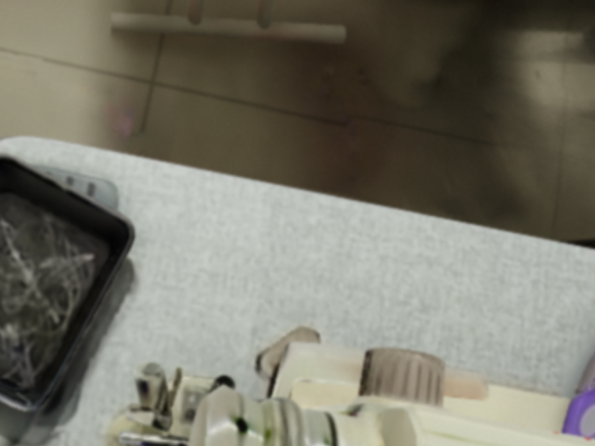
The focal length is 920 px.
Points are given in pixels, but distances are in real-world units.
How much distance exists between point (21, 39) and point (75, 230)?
2.811 feet

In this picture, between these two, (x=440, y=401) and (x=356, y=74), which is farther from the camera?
(x=356, y=74)

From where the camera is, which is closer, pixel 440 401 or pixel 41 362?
pixel 440 401

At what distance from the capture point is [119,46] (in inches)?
51.41

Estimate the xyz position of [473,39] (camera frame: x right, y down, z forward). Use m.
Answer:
(0.261, -0.274, 1.424)

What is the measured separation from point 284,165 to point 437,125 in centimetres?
23.9

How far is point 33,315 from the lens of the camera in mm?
492

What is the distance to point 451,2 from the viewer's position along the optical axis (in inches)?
56.32

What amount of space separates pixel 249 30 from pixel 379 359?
3.258 feet

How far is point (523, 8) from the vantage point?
4.768 feet

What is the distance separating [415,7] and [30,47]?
57.5 centimetres

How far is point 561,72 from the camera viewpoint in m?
1.44

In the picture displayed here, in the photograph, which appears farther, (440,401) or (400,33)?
(400,33)

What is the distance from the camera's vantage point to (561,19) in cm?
146.2

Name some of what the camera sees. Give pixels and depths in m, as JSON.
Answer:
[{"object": "sewing machine dial", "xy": [392, 368], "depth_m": 0.392}]

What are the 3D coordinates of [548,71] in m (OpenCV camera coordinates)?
(0.374, -0.227, 1.437)

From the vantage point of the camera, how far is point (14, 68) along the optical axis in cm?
126.6

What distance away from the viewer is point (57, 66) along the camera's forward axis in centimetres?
128.0
